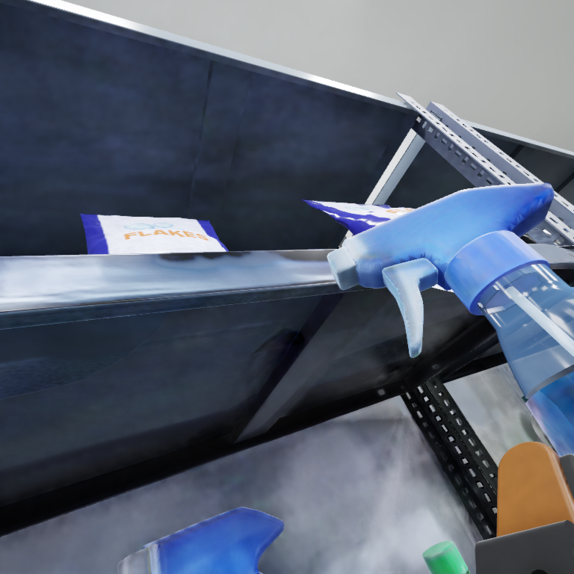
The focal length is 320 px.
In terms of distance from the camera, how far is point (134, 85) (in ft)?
1.40

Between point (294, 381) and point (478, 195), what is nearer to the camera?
point (478, 195)

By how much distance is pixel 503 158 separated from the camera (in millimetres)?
542

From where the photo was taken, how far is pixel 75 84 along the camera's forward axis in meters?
0.40

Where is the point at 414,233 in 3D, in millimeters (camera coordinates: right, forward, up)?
(55, 140, 23)

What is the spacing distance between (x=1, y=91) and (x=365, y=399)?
695 millimetres

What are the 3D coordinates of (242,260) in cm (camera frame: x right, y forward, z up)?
(-2.3, 17.0, 1.4)

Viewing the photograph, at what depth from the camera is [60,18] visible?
335 mm

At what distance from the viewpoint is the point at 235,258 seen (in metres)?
0.17

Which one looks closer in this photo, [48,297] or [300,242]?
[48,297]

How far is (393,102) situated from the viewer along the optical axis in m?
0.57

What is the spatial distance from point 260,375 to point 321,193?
0.49 meters

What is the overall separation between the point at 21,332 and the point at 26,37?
0.39m

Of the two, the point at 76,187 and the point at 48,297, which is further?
the point at 76,187

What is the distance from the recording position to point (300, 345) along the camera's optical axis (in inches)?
11.31

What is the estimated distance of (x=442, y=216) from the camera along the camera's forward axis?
0.459 feet

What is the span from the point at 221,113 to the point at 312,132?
17.6 centimetres

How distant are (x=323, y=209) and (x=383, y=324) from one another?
175 millimetres

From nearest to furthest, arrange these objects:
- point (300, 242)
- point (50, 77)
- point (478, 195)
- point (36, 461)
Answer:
point (478, 195) → point (36, 461) → point (50, 77) → point (300, 242)

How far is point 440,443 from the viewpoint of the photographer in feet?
1.98

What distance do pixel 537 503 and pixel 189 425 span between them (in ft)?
1.21

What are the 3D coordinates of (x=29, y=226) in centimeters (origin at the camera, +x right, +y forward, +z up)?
(-41.7, 52.4, 9.7)

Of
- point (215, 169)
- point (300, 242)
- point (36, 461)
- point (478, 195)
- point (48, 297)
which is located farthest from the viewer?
point (300, 242)
